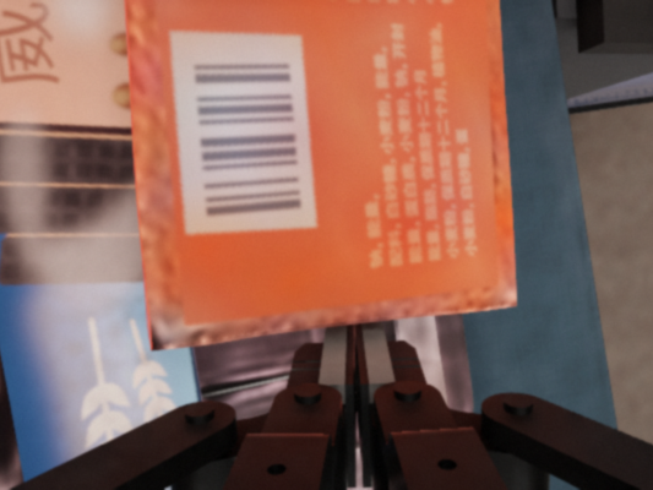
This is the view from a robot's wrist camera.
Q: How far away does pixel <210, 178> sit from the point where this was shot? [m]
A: About 0.135 m.
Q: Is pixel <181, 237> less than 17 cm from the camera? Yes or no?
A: Yes.
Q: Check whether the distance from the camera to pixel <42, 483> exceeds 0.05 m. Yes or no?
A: Yes.
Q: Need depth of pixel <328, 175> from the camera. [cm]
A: About 14.2 cm.
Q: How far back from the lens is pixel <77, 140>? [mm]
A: About 182 mm.
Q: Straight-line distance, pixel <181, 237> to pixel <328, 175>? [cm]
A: About 3.4 cm.
